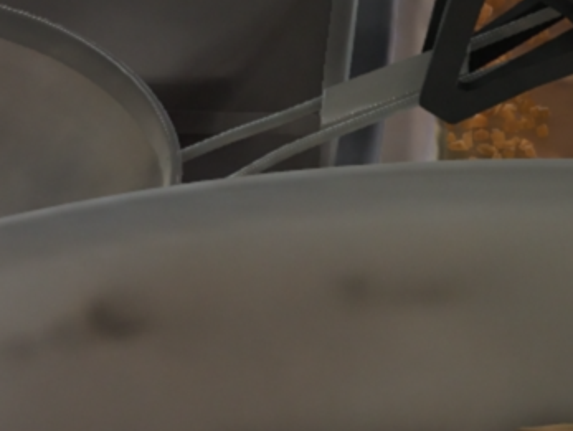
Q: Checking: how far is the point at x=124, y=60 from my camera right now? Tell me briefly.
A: About 125.9 centimeters.
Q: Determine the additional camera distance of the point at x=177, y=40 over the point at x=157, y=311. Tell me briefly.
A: 62.1 centimeters more distance.
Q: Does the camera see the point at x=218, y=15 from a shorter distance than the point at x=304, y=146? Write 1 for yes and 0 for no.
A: 0
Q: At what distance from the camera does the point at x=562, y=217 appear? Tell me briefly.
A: I'd estimate 62.6 centimeters.
